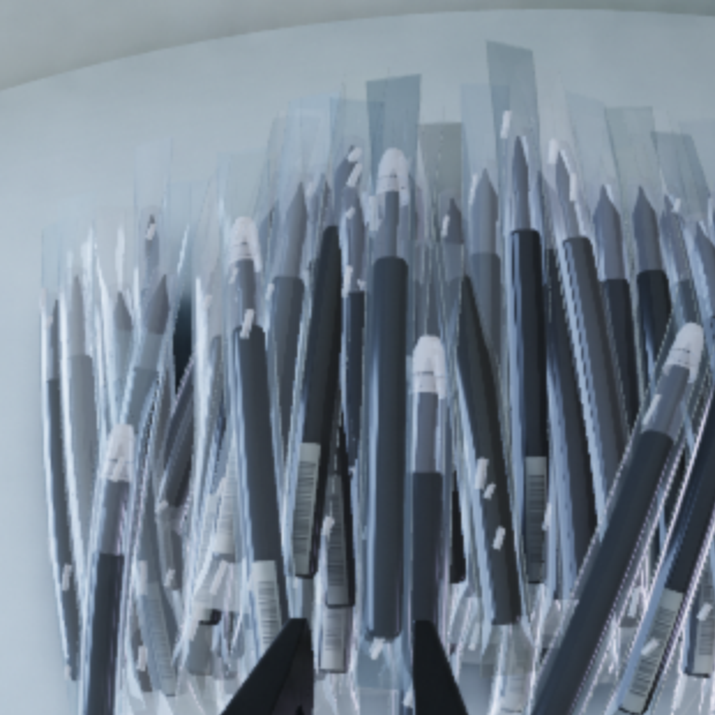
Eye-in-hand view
The black pen at 388,593 — depth? A rough figure will do.
Roughly 6 inches
Quick one: depth of the point at 49,31? A rough figure will do.
Roughly 10 inches
The point at 457,91: more than 20 inches from the lens or not? Yes or no?
No
dist the black pen at 388,593 to the point at 187,171? A rough figure will do.
Roughly 6 inches
Calculate the distance from the point at 457,91 to the point at 14,236. A rough figure will do.
Roughly 6 inches
Tell me the distance from the viewpoint to the point at 116,40. A rough figure will do.
Roughly 10 inches
